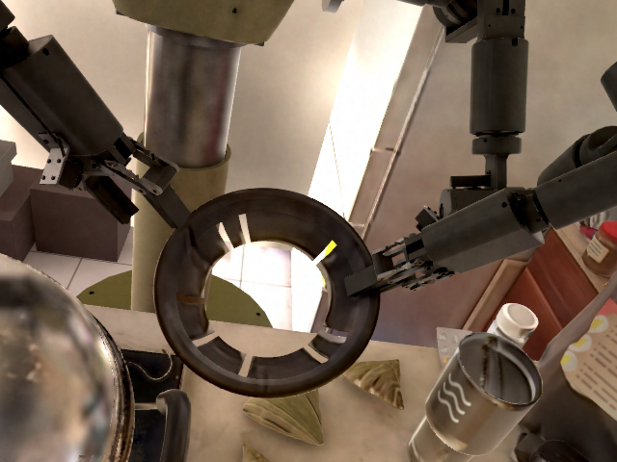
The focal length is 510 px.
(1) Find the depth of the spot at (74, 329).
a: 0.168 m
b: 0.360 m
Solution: b
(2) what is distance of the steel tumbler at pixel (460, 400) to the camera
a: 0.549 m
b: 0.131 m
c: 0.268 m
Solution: a
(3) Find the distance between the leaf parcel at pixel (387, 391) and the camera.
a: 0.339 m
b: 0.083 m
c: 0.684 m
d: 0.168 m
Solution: c
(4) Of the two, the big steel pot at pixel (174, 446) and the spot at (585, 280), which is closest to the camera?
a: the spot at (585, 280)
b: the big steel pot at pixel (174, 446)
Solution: b
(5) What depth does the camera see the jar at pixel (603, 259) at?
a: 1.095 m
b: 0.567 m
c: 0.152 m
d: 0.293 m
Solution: a
